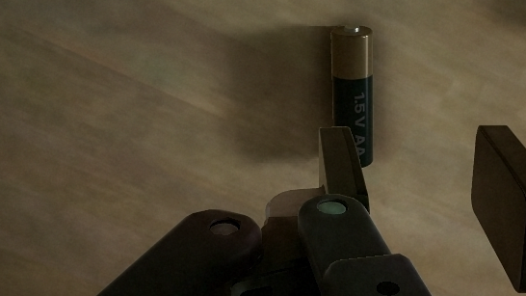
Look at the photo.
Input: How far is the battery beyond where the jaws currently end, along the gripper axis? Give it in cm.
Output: 7.5 cm
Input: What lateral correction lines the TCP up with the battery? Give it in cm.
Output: Left 0.7 cm
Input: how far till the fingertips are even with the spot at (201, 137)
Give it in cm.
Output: 9.0 cm
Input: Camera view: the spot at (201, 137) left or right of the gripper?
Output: Left
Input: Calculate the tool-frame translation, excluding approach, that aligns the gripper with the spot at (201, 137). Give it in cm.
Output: Left 6.0 cm, then down 3.1 cm
